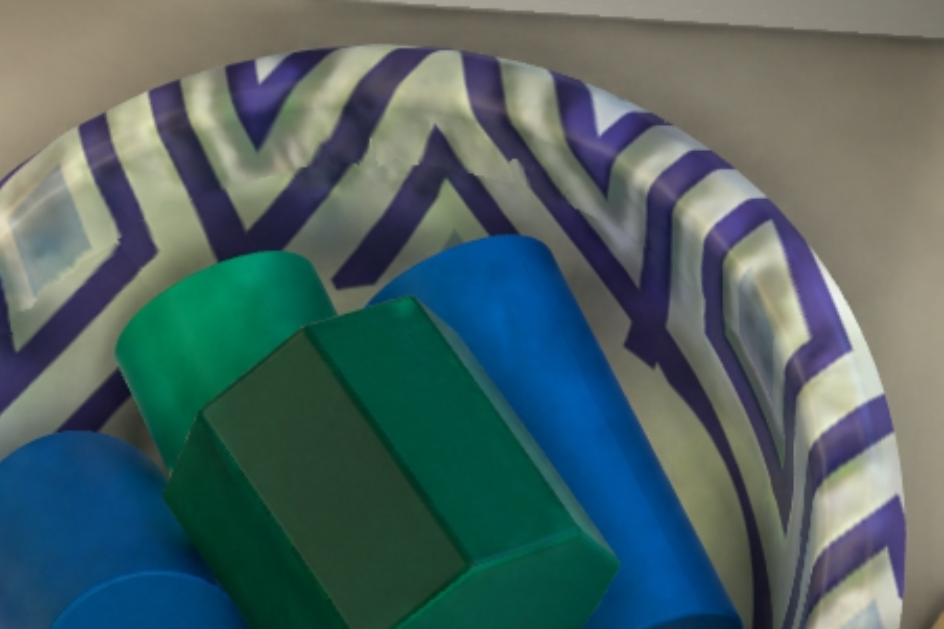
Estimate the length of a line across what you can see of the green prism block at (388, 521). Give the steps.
True size ~ 4.1 cm
Opposite edges: (246, 622), (524, 426)
Apparent size = sqrt((524 - 246)**2 + (622 - 426)**2) = 340 px
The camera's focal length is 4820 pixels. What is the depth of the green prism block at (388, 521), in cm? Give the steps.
Depth = focal length * true size / apparent size = 4820 * 4.1 / 340 = 58.1 cm
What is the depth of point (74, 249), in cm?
64.8
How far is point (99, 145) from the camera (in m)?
0.643
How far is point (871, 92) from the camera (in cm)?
65.5
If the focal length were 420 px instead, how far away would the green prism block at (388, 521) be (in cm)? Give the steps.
Depth = focal length * true size / apparent size = 420 * 4.1 / 340 = 5.1 cm
